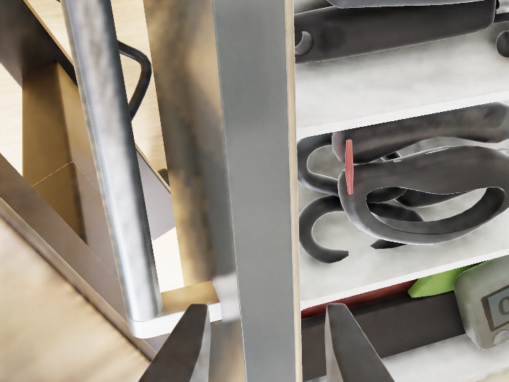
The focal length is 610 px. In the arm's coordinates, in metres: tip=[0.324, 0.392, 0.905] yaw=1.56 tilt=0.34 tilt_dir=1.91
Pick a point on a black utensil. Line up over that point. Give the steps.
Black utensil: pixel (491, 127)
Spot straight below the gripper: above the image
Error right in the image ≈ 0.154 m
Error up in the image ≈ -0.029 m
Image right, in the arm's axes = (cos(yaw), sin(yaw)) = (cos(1.56), sin(1.56)) = (0.011, 1.000)
Image up, in the arm's axes = (-sin(yaw), cos(yaw)) = (-1.000, 0.011)
Move = error right × image right + error up × image up = 0.154 × (0.011, 1.000) + (-0.029) × (-1.000, 0.011) = (0.031, 0.154) m
Goal = tip + move = (0.324, 0.392) + (0.031, 0.154) = (0.355, 0.546) m
Distance to move = √(0.031² + 0.154²) = 0.157 m
Lined up before moving (within 0.02 m)? 0.157 ≥ 0.02, so no
